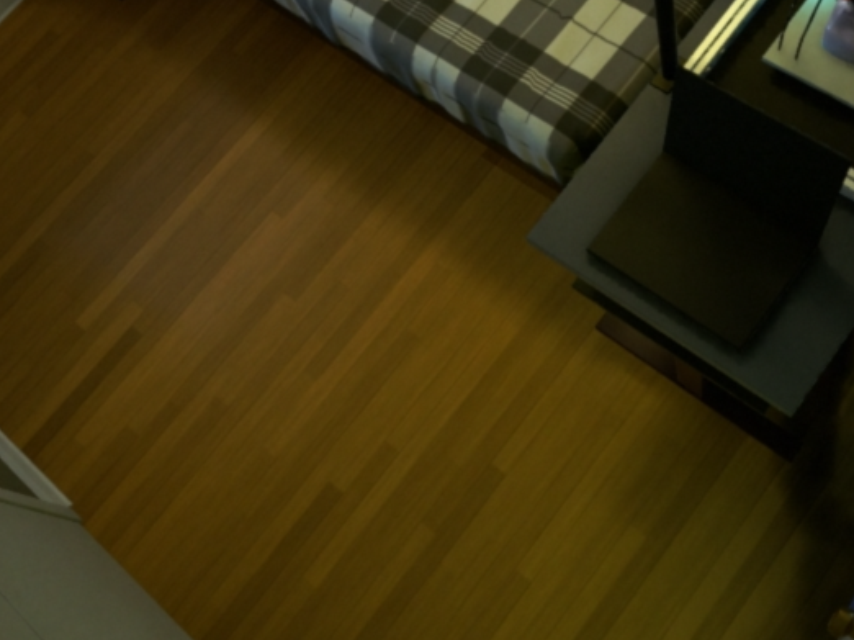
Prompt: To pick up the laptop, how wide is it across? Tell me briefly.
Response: 1.2 feet or so.

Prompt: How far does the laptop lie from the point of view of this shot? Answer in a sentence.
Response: I'd estimate 6.5 feet.

